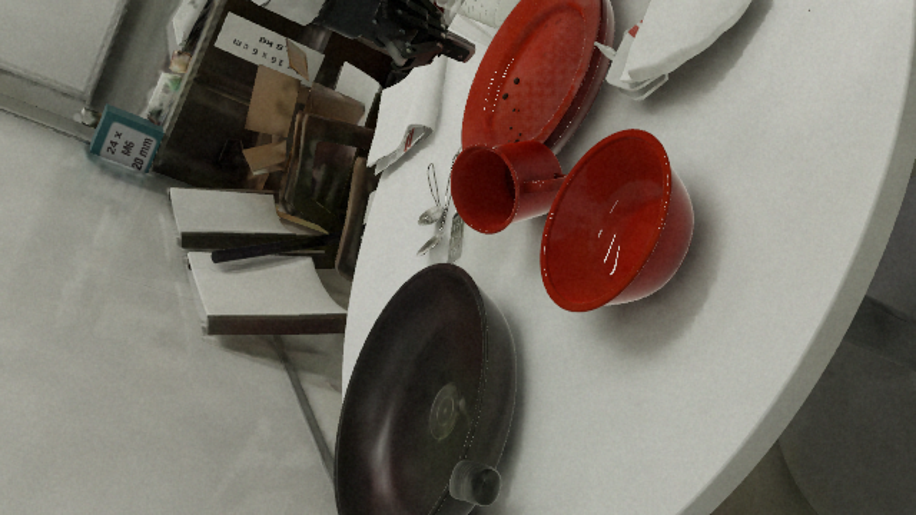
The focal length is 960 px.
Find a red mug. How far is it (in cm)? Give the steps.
Pixel: (483, 205)
Endpoints: (452, 201), (558, 159)
Apparent span = sqrt((558 - 452)**2 + (201 - 159)**2) = 114 px
Physical span ~ 11.6 cm
Distance = focal length * physical span / apparent span = 960 * 11.6 / 114 = 97.7 cm
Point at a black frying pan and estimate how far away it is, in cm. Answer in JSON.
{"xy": [460, 341], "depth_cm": 107.1}
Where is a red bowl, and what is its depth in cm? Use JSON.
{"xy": [634, 196], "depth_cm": 87.0}
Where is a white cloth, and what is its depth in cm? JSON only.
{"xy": [643, 69], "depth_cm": 85.7}
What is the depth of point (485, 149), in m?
0.951
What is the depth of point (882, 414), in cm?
141.1
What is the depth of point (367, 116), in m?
2.573
